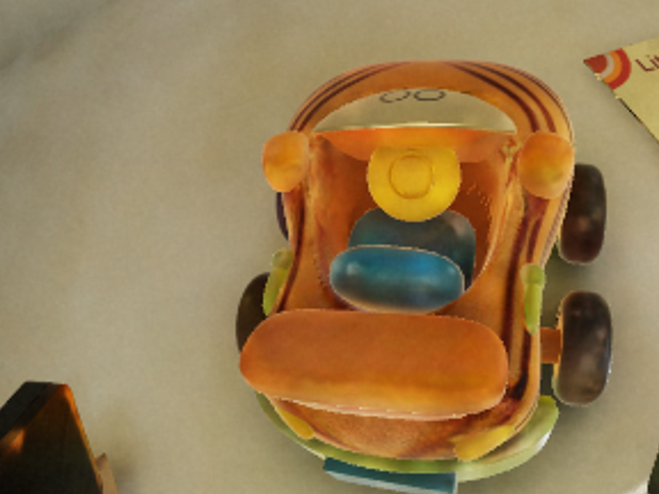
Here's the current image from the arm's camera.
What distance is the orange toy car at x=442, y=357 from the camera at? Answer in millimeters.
around 92 mm
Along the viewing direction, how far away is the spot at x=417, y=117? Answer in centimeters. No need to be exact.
around 11 cm
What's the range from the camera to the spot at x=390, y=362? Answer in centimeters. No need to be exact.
around 9 cm
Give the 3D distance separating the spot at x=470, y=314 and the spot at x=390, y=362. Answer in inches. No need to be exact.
around 1 in
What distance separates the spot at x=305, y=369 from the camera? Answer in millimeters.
around 97 mm
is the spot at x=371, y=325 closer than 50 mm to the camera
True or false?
false
